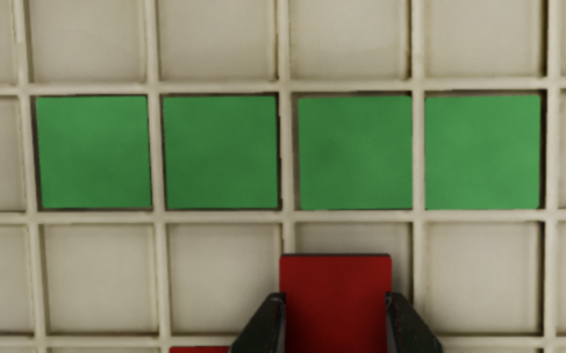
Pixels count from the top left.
[request] Camera distance of the green tile near (355, 165)?
A) 12.5 cm
B) 45.8 cm
C) 87.8 cm
D) 23.9 cm
[reply] A) 12.5 cm
[request] The red tile near (344, 319): more than 9 cm from the lens or not?
A) No
B) Yes
[reply] B) Yes
[request] Determine the distance from the red tile near (344, 319) to the green tile near (355, 165).
A) 5.9 cm
B) 3.4 cm
C) 2.0 cm
[reply] B) 3.4 cm
[request] Range to the surface at (83, 285)?
A) 26.1 cm
B) 7.4 cm
C) 13.9 cm
[reply] C) 13.9 cm
